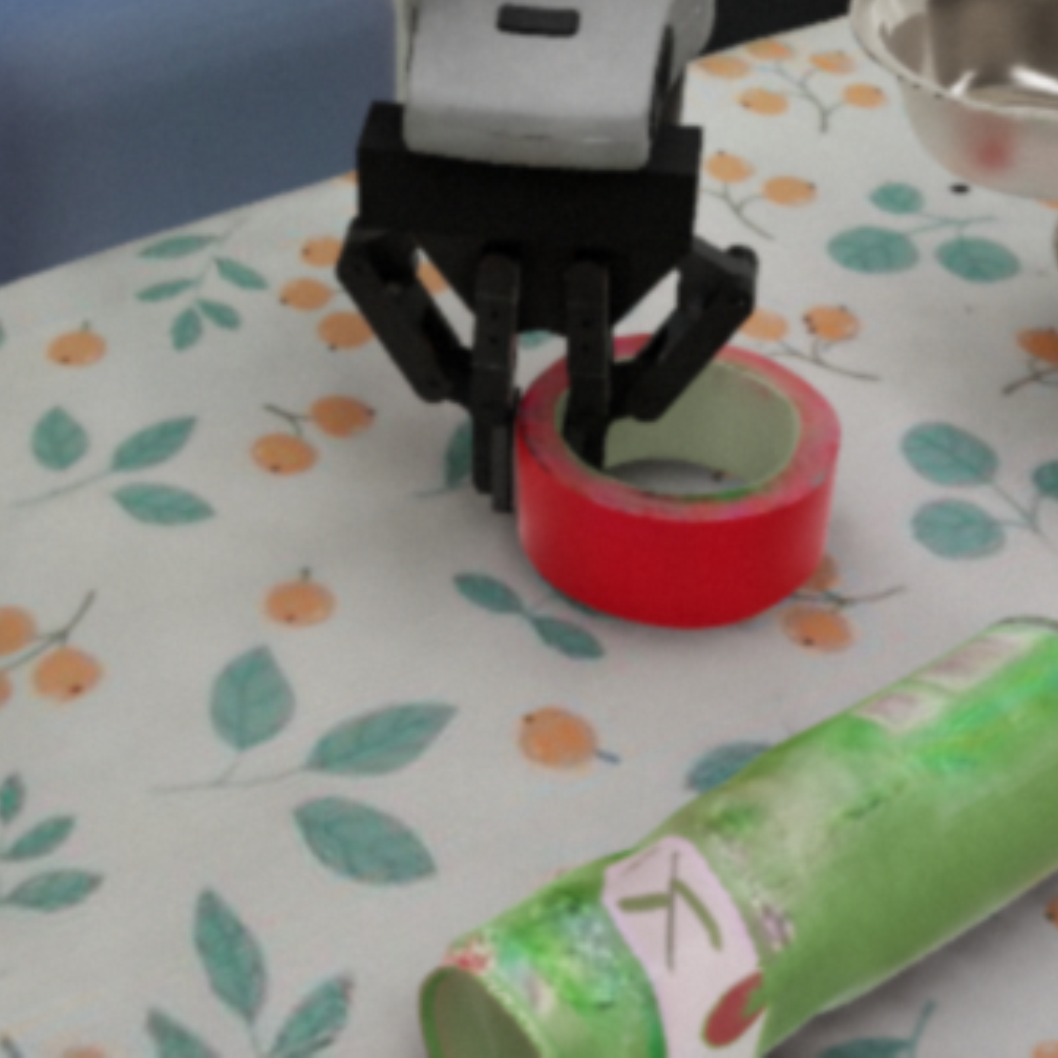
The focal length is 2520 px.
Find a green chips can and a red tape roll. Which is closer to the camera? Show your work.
Green chips can: at (691, 939), depth ≈ 61.3 cm
Red tape roll: at (599, 565), depth ≈ 78.1 cm
Comparison: 61.3 < 78.1
Closer to the camera: green chips can
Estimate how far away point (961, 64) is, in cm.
84.3
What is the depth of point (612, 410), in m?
0.793
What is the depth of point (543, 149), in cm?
64.5
